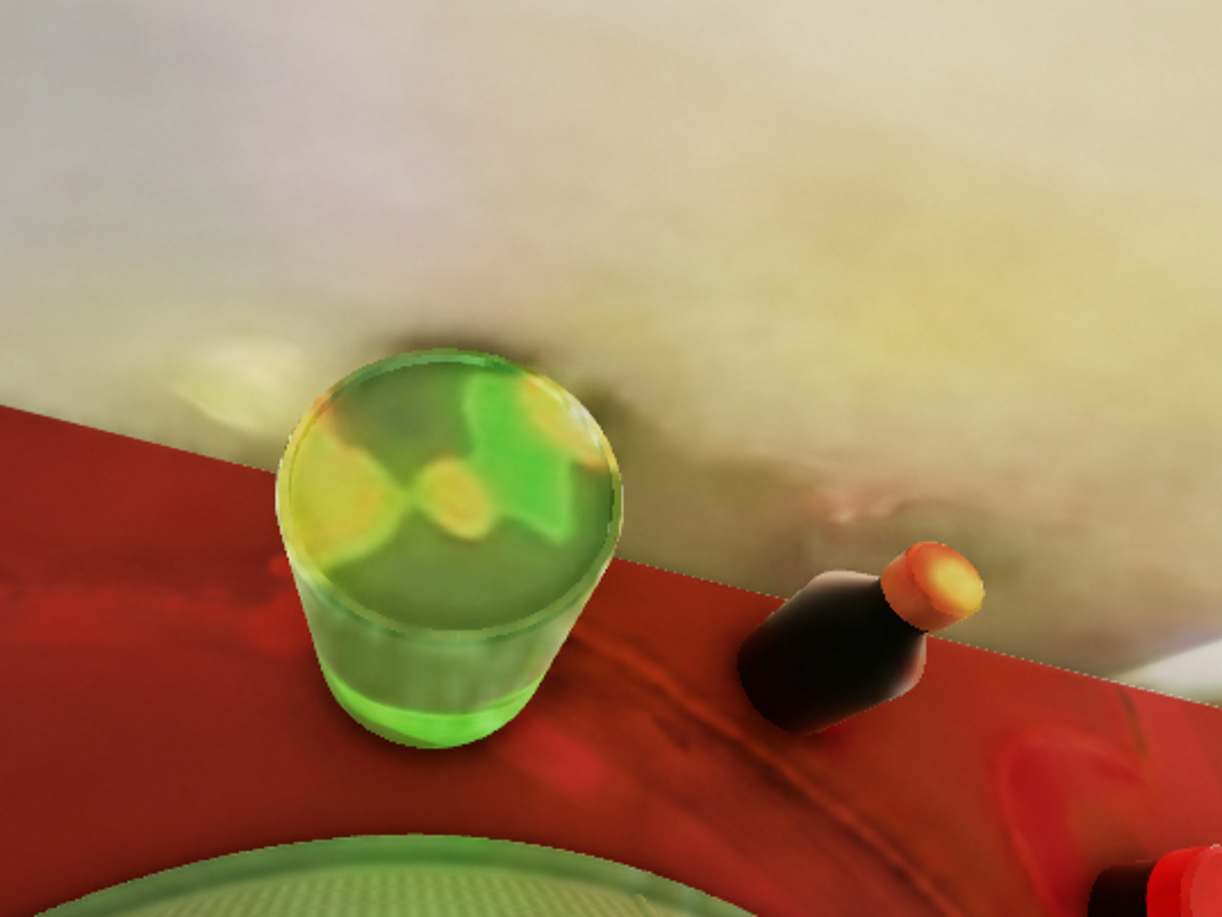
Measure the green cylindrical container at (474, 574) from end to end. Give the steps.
True span ≈ 11.1 cm
Endpoints: (405, 352), (513, 716)
Span in the image = sqrt((513 - 405)^2 + (716 - 352)^2) = 380 px
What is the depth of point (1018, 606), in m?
0.244
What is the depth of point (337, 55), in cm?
13.4
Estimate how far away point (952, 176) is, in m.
0.130
